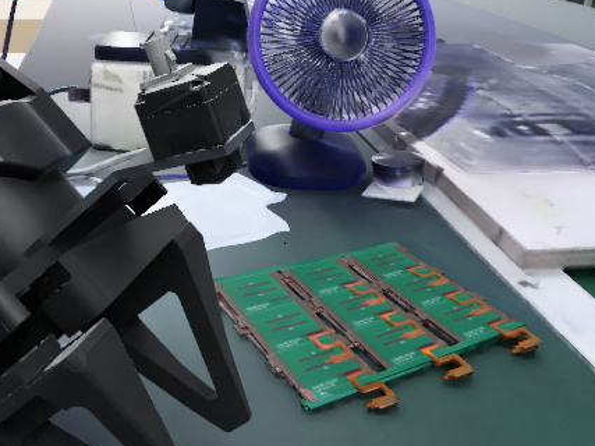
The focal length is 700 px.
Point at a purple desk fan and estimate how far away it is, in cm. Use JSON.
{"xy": [367, 50], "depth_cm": 53.2}
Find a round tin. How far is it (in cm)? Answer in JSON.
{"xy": [389, 165], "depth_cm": 57.6}
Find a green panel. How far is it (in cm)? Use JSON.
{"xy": [315, 400], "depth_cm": 33.8}
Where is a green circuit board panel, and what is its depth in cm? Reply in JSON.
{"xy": [264, 297], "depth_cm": 41.7}
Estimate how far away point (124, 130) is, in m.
0.638
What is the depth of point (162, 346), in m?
0.290
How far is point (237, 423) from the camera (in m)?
0.275
